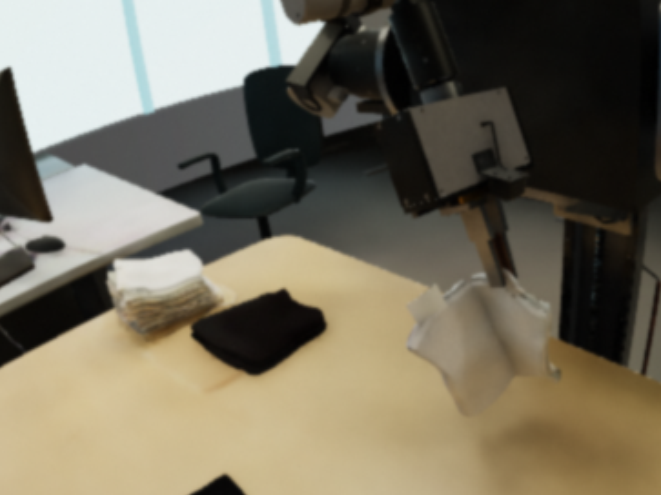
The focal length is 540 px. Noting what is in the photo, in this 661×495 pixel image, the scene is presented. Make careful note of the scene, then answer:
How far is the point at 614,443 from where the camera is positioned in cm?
52.1

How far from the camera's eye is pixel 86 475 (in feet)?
2.050

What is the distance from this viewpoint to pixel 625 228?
28.94 inches

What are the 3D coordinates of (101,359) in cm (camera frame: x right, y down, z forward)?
(-41.4, 18.5, 89.5)

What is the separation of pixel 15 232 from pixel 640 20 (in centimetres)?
186.4

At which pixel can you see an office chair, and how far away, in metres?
[281, 155], 2.293 metres

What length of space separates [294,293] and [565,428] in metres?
0.560

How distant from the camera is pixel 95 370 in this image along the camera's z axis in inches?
34.03

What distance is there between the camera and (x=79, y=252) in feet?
4.298

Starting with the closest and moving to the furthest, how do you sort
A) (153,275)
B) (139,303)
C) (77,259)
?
(139,303) < (153,275) < (77,259)

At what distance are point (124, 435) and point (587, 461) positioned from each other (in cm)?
60.3

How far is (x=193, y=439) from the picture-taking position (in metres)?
0.662

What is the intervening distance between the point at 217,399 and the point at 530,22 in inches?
24.68

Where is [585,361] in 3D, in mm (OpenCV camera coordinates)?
(346, 150, 666)

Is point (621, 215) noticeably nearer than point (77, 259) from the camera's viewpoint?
Yes

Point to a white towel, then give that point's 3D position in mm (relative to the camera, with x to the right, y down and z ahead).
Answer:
[483,359], at (160, 116, 541)

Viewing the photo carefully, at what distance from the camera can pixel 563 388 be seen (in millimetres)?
625

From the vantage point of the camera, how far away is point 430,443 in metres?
0.585

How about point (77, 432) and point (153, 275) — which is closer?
point (77, 432)
